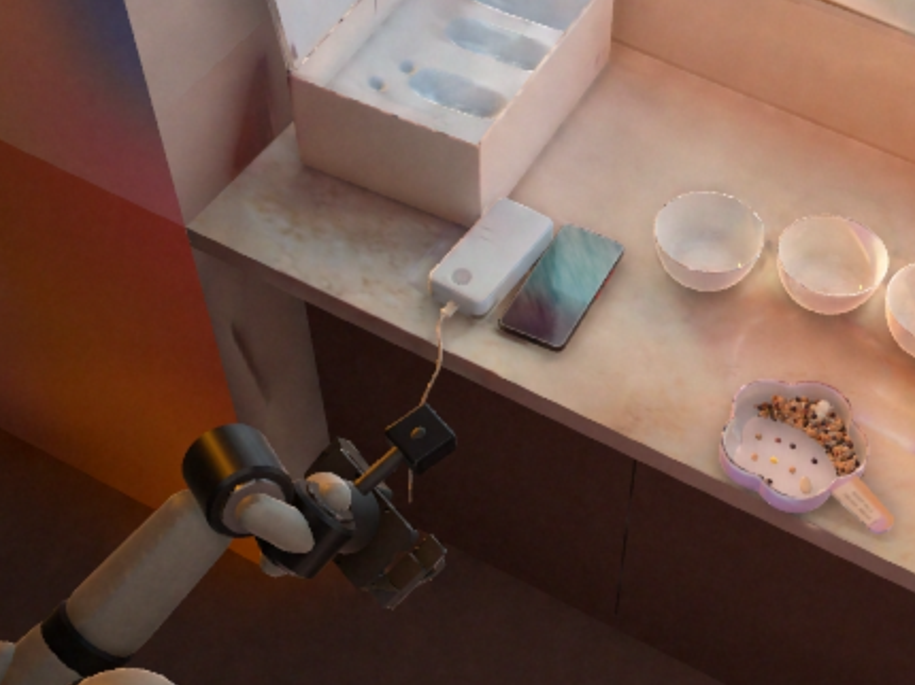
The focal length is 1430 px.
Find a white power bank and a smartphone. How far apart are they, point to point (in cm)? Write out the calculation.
White power bank: at (477, 279), depth ≈ 148.5 cm
Smartphone: at (579, 260), depth ≈ 153.6 cm
Difference across the image ≈ 10.9 cm
Depth difference = 153.6 − 148.5 = 5.1 cm
Distance = √(difference across the image² + depth difference²) = √(10.9² + 5.1²) = 12.0 cm
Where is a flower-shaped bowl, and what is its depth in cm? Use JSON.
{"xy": [741, 420], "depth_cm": 143.9}
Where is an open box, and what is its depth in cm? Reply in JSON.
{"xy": [350, 132], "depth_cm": 152.8}
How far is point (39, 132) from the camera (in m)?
1.54
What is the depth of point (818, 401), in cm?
143.6
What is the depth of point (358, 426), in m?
2.02
